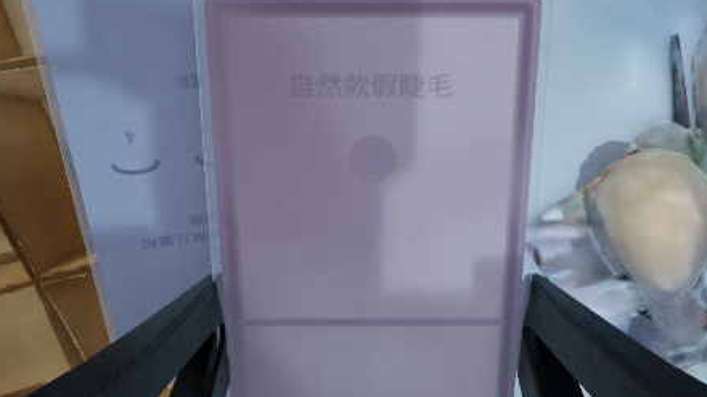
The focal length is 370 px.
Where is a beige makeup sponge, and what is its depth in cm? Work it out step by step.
Pixel: (670, 211)
Edges: (617, 160), (700, 271)
Size in pixels = √((700 - 617)² + (271 - 160)²) = 139 px
True size ≈ 5.6 cm
Distance = focal length · true size / size in pixels = 370 · 5.6 / 139 = 14.9 cm
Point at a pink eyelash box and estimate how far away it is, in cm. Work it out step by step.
Pixel: (330, 314)
Edges: (212, 272), (531, 272)
Size in pixels = 531 - 212 = 319 px
True size ≈ 7.3 cm
Distance = focal length · true size / size in pixels = 370 · 7.3 / 319 = 8.5 cm
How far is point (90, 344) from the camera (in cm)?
23.4
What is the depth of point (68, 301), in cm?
22.8
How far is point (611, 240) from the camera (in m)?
0.165
